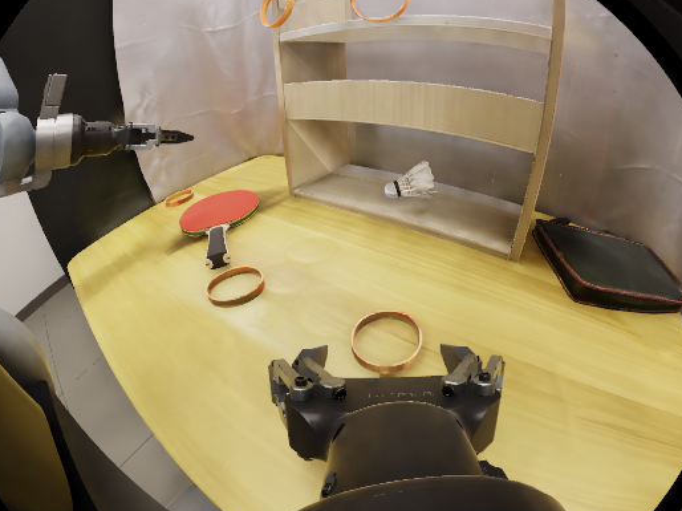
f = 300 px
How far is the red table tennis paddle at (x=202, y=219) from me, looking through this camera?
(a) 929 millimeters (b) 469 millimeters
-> (b) 469 millimeters
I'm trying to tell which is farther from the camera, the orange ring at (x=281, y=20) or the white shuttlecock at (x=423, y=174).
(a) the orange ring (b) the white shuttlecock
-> (b) the white shuttlecock
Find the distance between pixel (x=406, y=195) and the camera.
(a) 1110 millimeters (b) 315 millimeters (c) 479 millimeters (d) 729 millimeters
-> (c) 479 millimeters
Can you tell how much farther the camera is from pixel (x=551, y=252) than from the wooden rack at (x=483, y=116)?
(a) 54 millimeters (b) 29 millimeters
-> (a) 54 millimeters
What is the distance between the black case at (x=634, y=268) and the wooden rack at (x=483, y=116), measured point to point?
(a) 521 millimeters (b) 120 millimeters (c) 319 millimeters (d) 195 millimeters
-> (c) 319 millimeters
